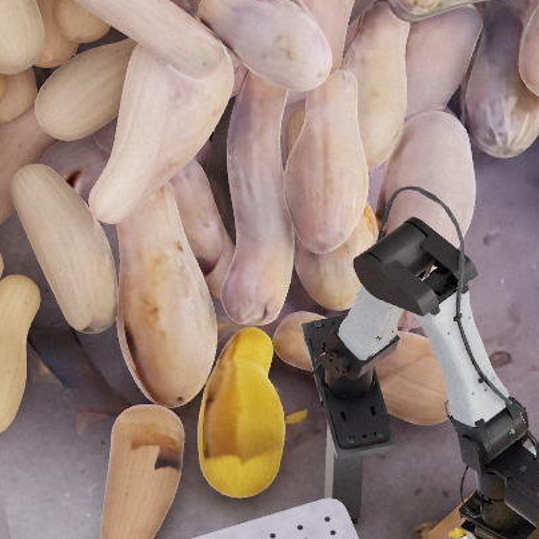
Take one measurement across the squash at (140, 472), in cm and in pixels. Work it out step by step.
True size ≈ 10.1 cm
Opposite edges: (108, 469), (179, 477)
Size in pixels = sqrt((179 - 108)^2 + (477 - 469)^2) = 71 px
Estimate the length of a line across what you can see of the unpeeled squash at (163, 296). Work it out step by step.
True size ≈ 13.4 cm
Opposite edges: (117, 312), (206, 283)
Size in pixels = sqrt((206 - 117)^2 + (312 - 283)^2) = 94 px
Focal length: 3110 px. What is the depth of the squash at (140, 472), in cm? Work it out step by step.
Distance = focal length * true size / size in pixels = 3110 * 10.1 / 71 = 442.4 cm
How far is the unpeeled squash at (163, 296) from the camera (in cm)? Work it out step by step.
Distance = focal length * true size / size in pixels = 3110 * 13.4 / 94 = 443.3 cm
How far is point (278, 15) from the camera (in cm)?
440.3
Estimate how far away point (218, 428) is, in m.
4.333
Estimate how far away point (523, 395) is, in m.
4.511
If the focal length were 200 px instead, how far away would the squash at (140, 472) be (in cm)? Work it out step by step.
Distance = focal length * true size / size in pixels = 200 * 10.1 / 71 = 28.5 cm
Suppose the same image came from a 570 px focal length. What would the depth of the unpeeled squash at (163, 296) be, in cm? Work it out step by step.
Distance = focal length * true size / size in pixels = 570 * 13.4 / 94 = 81.3 cm
